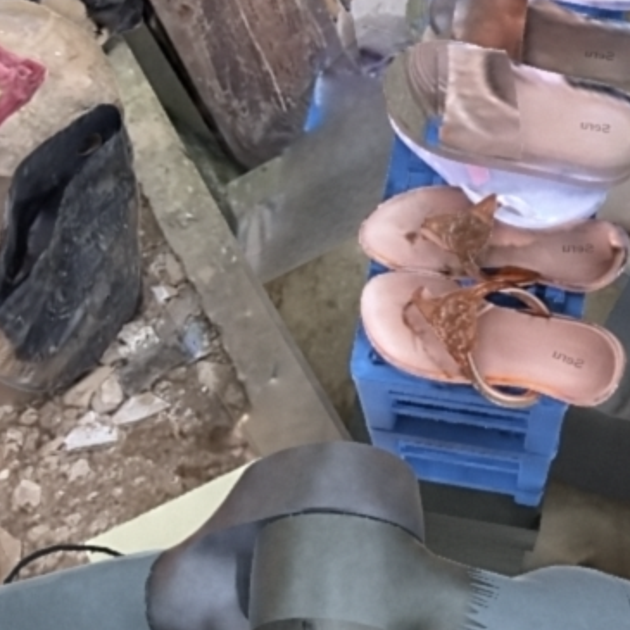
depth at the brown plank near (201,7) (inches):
55.0
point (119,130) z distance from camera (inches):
48.2
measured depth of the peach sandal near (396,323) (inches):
34.6
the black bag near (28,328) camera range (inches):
46.2
